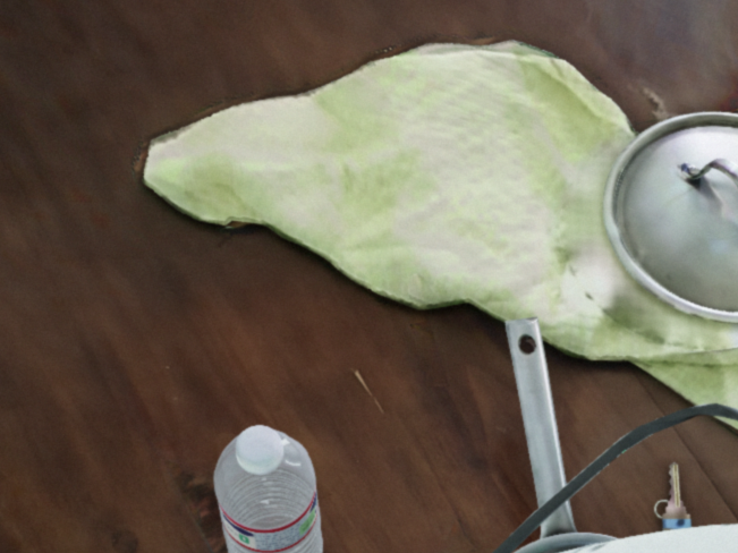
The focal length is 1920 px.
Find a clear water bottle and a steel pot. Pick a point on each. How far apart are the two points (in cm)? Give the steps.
Clear water bottle: pixel (285, 542), depth: about 122.8 cm
Steel pot: pixel (543, 451), depth: about 128.8 cm
Gap across the image: about 17.7 cm
Depth gap = 128.8 - 122.8 = 6.0 cm
Distance = sqrt(gap across the image^2 + depth gap^2) = sqrt(17.7^2 + 6.0^2) = 18.7 cm
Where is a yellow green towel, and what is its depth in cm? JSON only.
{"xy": [505, 205], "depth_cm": 147.3}
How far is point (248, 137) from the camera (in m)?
1.51
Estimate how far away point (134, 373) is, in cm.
141.3
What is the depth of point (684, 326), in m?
1.42
